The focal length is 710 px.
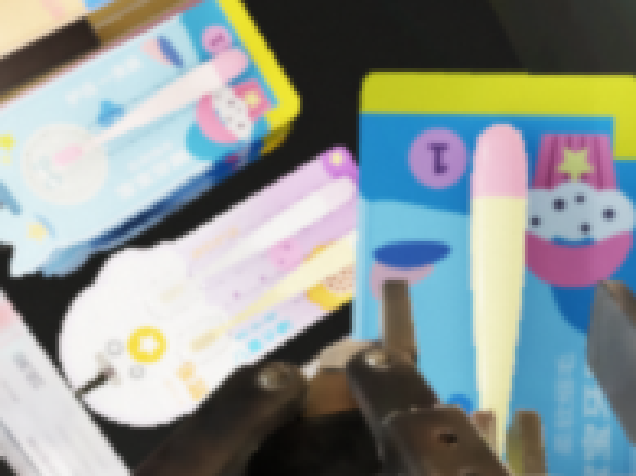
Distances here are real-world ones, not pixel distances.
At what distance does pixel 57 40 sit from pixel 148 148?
3.47 inches

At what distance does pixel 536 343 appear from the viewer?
0.203 metres

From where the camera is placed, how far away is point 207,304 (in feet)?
1.419

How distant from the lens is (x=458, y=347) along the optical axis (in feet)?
0.674

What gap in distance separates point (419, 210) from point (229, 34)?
282 millimetres

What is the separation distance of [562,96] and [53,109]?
1.057 feet

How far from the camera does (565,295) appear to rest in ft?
0.668

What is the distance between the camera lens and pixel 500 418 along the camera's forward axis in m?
0.194

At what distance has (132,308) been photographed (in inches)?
16.73

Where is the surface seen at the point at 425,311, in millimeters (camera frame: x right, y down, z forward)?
(33, 22, 207)

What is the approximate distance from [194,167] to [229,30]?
0.087 metres

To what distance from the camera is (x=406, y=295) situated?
0.152m

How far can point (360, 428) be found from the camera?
0.118 meters

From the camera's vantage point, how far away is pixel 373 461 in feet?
0.396

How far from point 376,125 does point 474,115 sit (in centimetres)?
2.9

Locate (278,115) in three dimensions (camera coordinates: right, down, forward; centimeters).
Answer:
(-2.3, -7.5, 45.5)

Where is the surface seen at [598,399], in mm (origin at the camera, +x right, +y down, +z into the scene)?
(84, 48, 201)

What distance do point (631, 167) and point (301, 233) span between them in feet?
0.859
